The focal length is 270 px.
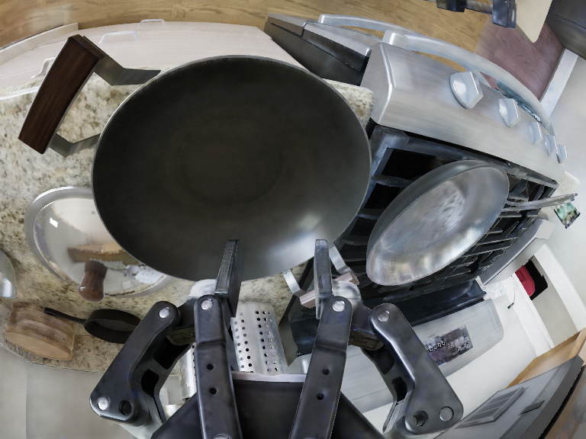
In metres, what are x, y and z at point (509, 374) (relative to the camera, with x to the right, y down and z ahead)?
(0.890, 0.639, 0.698)

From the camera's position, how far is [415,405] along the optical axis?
0.067 meters

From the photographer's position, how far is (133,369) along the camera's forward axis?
2.99 inches

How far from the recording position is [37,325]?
350 millimetres

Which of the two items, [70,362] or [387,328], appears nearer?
[387,328]

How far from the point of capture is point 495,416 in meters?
0.421

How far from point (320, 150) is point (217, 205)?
0.140 meters

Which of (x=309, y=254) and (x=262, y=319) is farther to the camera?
(x=262, y=319)

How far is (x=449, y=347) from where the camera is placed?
598 millimetres

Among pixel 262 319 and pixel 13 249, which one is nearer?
pixel 13 249

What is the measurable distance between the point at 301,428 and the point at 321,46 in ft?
1.570

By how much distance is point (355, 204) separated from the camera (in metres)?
0.285

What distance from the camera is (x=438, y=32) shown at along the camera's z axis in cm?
98.2

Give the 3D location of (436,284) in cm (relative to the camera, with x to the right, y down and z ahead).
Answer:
(43.0, 19.5, 69.7)

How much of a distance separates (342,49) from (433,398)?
15.39 inches

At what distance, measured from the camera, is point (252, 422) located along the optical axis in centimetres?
6.7

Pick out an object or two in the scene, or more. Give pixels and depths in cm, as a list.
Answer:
- oven door [330, 40]: 35.0 cm
- grate [462, 260]: 61.2 cm
- small black skillet [104, 324]: 48.0 cm
- silver frying pan [417, 247]: 44.8 cm
- stove knob [463, 84]: 25.4 cm

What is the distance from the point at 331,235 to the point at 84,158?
30.1 centimetres
